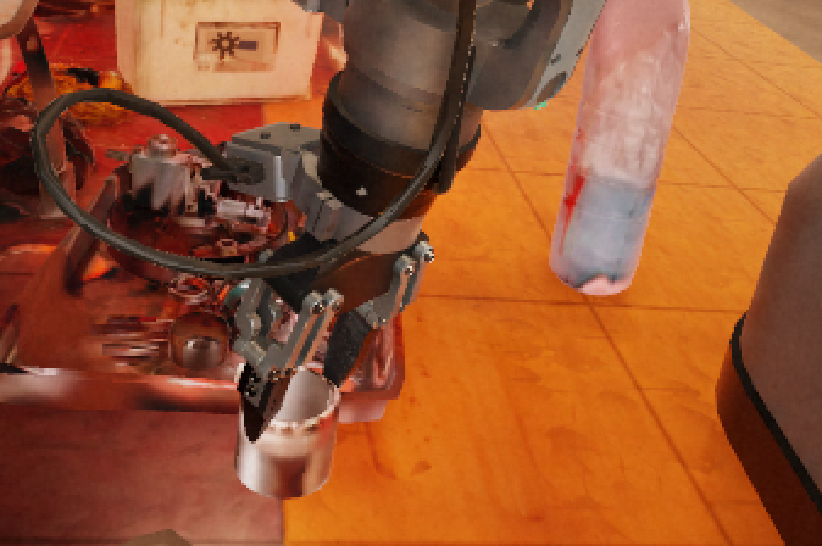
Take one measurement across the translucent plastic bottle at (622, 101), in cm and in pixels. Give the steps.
Real span ≈ 8.0 cm
Edge pixels: (580, 93), (675, 112)
Apparent span = √((675 − 580)² + (112 − 93)²) = 97 px
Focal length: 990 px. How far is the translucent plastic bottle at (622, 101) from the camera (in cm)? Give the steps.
Depth = focal length × real span / apparent span = 990 × 8.0 / 97 = 81.6 cm
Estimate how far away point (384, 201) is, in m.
0.415
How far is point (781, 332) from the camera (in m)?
0.605
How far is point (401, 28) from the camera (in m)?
0.369
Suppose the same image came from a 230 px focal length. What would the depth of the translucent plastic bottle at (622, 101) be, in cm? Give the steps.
Depth = focal length × real span / apparent span = 230 × 8.0 / 97 = 19.0 cm
